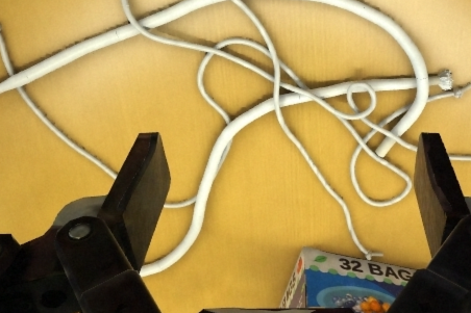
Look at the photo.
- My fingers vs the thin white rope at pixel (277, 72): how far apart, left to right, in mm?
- 33 millimetres left
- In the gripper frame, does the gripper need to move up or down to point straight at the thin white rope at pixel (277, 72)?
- Down
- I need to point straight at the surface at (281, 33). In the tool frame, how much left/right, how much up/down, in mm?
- 29 millimetres left, 146 millimetres down
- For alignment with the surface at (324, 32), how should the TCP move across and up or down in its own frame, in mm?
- 18 millimetres right, 147 millimetres down
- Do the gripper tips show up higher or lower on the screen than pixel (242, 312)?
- Higher
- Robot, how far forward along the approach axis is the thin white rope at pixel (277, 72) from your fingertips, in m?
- Approximately 0.364 metres
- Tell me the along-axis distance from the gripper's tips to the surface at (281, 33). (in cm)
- Approximately 39.2 centimetres
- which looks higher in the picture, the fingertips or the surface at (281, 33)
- The surface at (281, 33)
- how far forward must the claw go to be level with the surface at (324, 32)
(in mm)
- Approximately 396 millimetres
